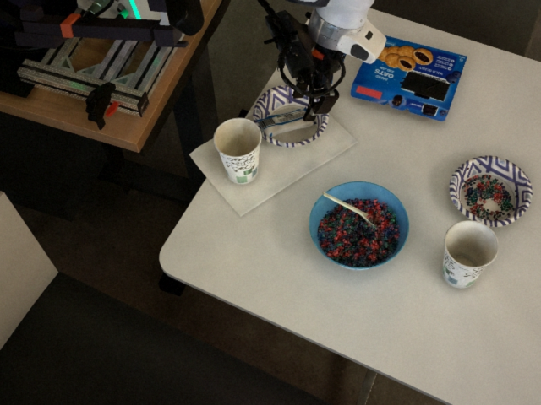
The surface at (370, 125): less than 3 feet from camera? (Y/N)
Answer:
N.
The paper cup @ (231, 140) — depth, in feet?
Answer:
4.6 feet.
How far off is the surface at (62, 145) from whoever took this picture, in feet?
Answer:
7.3 feet.
